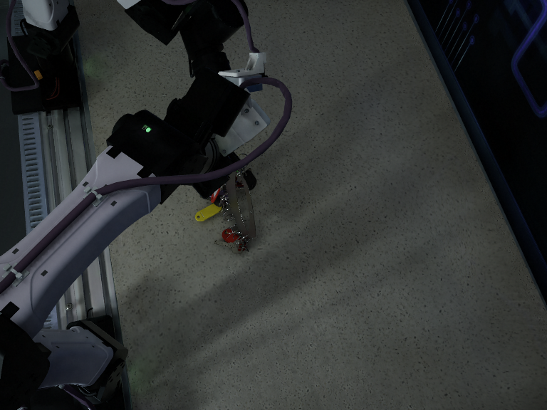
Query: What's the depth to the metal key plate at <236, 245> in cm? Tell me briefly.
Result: Around 101.8 cm.
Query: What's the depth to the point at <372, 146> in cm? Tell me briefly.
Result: Around 116.5 cm.
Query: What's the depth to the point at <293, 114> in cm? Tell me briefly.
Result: Around 118.3 cm.
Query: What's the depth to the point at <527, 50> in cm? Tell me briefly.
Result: Around 104.5 cm.
